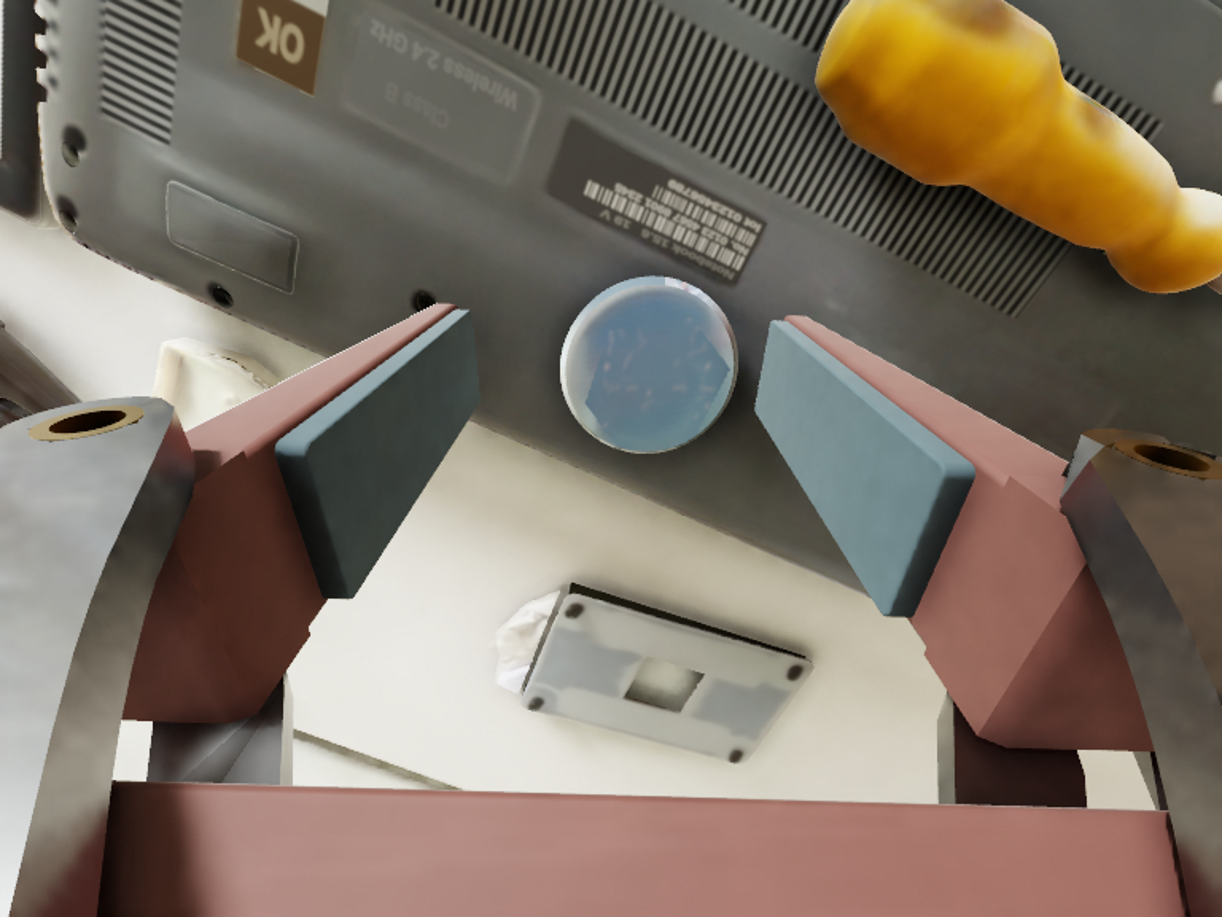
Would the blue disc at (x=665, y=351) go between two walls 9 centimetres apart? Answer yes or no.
Yes

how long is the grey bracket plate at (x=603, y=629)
10.4 centimetres

